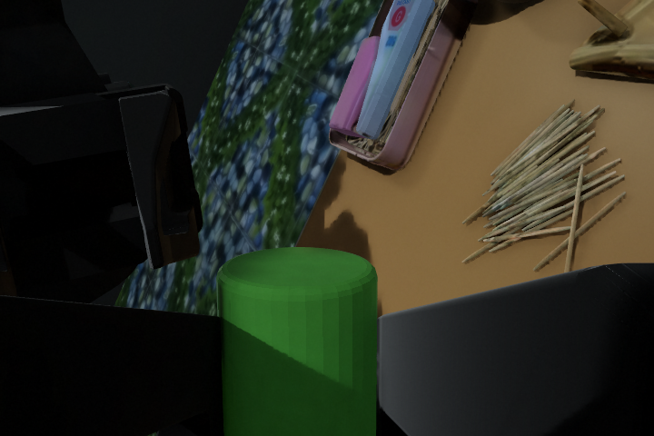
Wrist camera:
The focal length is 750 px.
(1) Given the gripper's current pointing direction, how far ahead of the fingertips is the pink tray at (410, 113)? In cm, please. No need to be exact.
Solution: 31
(2) How far do I shift left or right to line up with the pink tray at (410, 113)? In cm, please. No need to be exact.
Solution: 4 right
